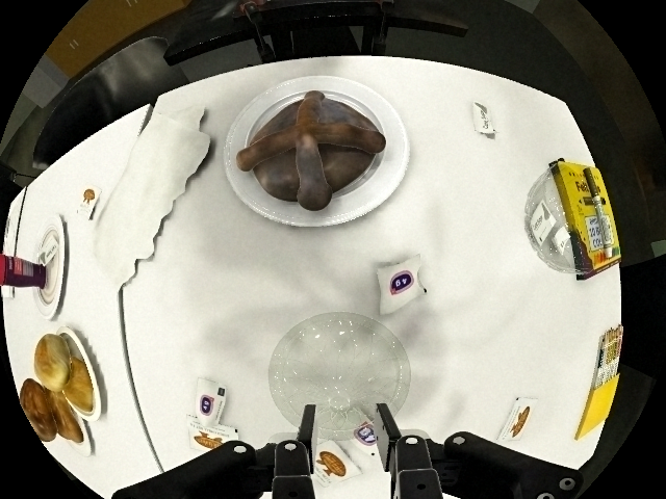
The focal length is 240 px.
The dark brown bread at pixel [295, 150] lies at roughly 19.5 centimetres from the camera.
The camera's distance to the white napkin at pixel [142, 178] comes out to 22.4 centimetres.
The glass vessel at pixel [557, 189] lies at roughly 20.0 centimetres from the camera.
